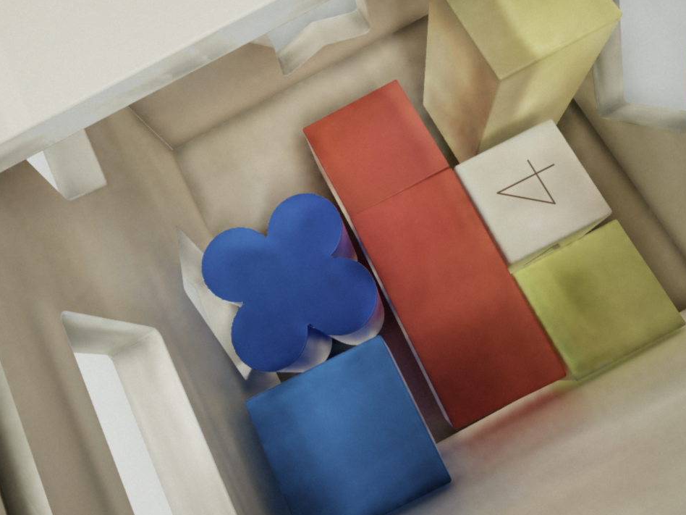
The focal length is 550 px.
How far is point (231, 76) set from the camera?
6.43 inches

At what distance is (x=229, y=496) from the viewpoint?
0.289 feet

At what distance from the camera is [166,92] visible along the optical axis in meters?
0.156

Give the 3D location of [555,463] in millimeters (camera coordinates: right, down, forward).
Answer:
(30, 29, 78)

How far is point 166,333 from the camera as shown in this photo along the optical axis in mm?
97

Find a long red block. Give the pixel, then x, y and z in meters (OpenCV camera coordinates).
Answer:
(456, 266), at (0.028, 0.002, 0.135)

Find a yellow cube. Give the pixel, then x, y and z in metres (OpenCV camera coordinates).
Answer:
[614, 290], at (0.065, 0.008, 0.130)

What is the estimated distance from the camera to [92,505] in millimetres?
55

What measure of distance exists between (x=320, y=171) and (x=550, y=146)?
7.0 centimetres

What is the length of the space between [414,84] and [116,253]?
0.390 feet

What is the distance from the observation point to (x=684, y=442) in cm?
6.0

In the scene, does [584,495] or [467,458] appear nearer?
[584,495]

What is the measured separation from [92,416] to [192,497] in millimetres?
33

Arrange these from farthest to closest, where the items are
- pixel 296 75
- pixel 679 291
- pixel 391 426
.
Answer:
pixel 296 75, pixel 679 291, pixel 391 426

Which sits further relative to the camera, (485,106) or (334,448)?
(485,106)

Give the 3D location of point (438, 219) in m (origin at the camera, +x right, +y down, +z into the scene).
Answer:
(0.024, -0.010, 0.138)

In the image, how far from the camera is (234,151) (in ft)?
0.593

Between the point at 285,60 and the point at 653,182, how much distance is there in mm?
117

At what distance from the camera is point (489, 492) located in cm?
8.1

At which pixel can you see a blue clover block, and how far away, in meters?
(273, 279), 0.127 meters

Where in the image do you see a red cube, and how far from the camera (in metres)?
(373, 162), 0.144 metres
